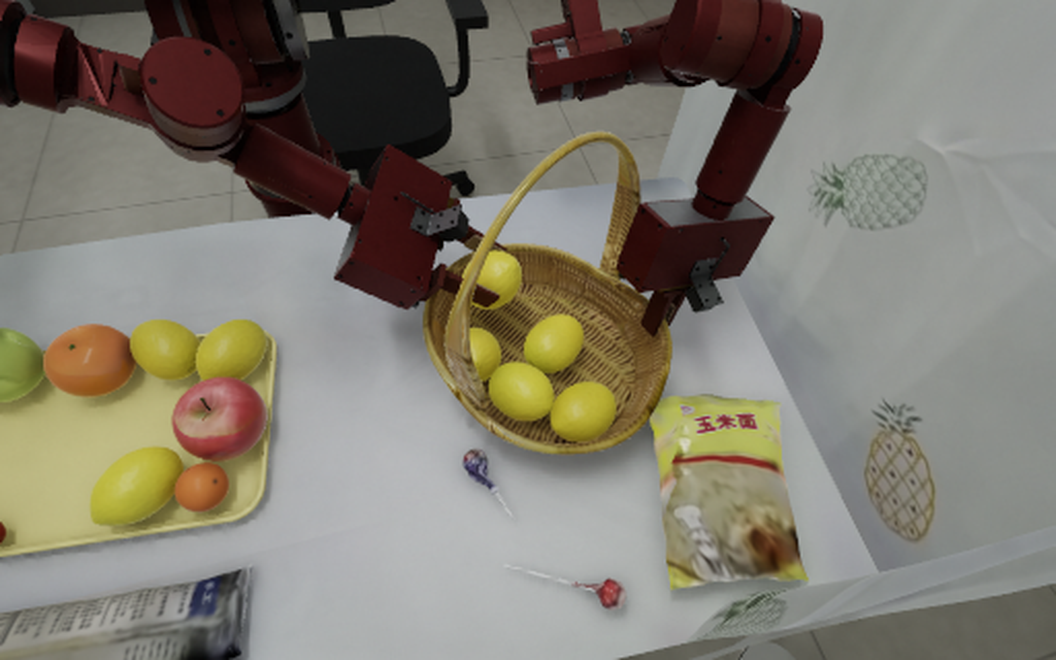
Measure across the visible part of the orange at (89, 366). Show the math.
True size: about 7.6 cm
Edge pixels: (89, 324), (89, 398)
Size in pixels = 398 - 324 = 74 px
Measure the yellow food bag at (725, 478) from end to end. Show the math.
True size: about 18.5 cm
Edge pixels: (716, 396), (738, 579)
Size in pixels = sqrt((738 - 716)^2 + (579 - 396)^2) = 184 px
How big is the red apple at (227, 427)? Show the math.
True size: about 8.0 cm
Edge pixels: (189, 389), (249, 449)
Size in pixels = sqrt((249 - 189)^2 + (449 - 389)^2) = 85 px
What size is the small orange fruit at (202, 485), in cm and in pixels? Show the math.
True size: about 4.5 cm
Edge pixels: (202, 462), (202, 510)
Size in pixels = 510 - 462 = 48 px
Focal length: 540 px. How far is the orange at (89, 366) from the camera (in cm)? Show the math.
Depth = focal length * true size / size in pixels = 540 * 7.6 / 74 = 55.5 cm
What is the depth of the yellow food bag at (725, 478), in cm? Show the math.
Depth = focal length * true size / size in pixels = 540 * 18.5 / 184 = 54.3 cm
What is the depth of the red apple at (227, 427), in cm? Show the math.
Depth = focal length * true size / size in pixels = 540 * 8.0 / 85 = 50.8 cm
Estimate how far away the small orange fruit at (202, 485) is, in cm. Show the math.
Depth = focal length * true size / size in pixels = 540 * 4.5 / 48 = 50.6 cm
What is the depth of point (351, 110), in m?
1.282
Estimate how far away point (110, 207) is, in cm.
170.5
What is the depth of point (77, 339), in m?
0.549
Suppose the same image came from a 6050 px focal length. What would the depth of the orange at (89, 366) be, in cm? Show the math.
Depth = focal length * true size / size in pixels = 6050 * 7.6 / 74 = 621.4 cm
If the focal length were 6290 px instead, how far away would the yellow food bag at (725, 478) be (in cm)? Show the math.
Depth = focal length * true size / size in pixels = 6290 * 18.5 / 184 = 632.4 cm
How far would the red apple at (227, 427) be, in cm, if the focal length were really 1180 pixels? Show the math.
Depth = focal length * true size / size in pixels = 1180 * 8.0 / 85 = 111.1 cm
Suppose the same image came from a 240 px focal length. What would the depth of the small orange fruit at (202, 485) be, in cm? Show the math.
Depth = focal length * true size / size in pixels = 240 * 4.5 / 48 = 22.5 cm
